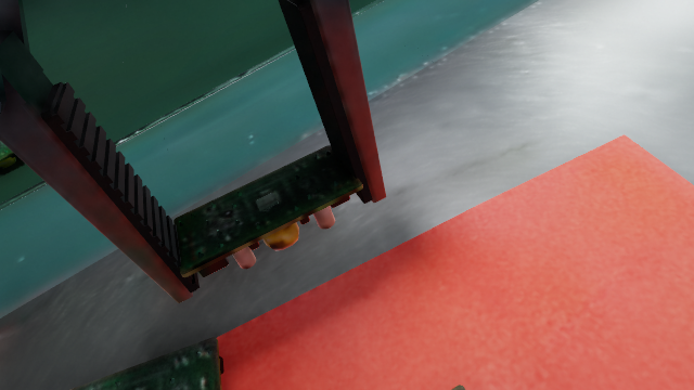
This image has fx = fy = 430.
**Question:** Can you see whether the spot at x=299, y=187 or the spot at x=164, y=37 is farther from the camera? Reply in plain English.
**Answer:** Seen from the camera, of the spot at x=299, y=187 and the spot at x=164, y=37 the further one is the spot at x=164, y=37.

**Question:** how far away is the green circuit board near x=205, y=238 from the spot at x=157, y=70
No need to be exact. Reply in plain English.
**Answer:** The Euclidean distance from the spot at x=157, y=70 to the green circuit board near x=205, y=238 measures 24 centimeters.

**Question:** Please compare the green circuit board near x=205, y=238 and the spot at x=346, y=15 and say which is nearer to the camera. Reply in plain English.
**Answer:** Between the green circuit board near x=205, y=238 and the spot at x=346, y=15, the lens is nearest to the spot at x=346, y=15.

